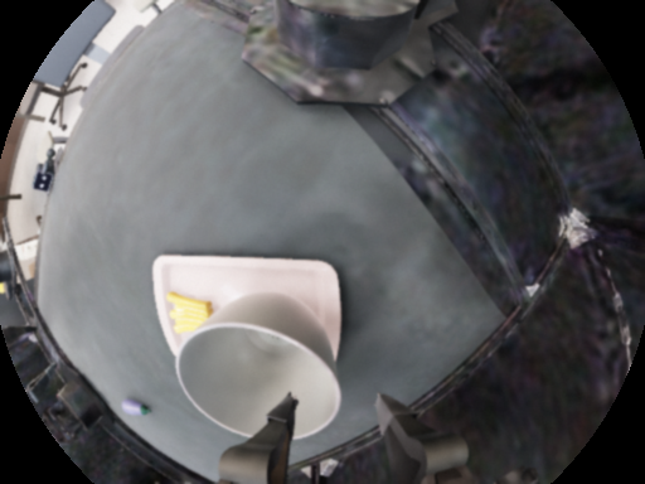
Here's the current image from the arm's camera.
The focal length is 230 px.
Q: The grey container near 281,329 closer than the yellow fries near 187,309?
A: yes
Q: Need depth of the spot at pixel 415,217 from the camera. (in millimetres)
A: About 221 mm from the camera.
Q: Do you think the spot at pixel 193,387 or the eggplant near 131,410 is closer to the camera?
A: The spot at pixel 193,387 is the nearer one.
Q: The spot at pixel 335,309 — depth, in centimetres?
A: 22.5 cm.
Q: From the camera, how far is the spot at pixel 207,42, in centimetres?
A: About 18.8 cm from the camera.
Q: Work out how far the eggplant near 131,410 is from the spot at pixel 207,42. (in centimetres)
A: Close to 63.0 cm.
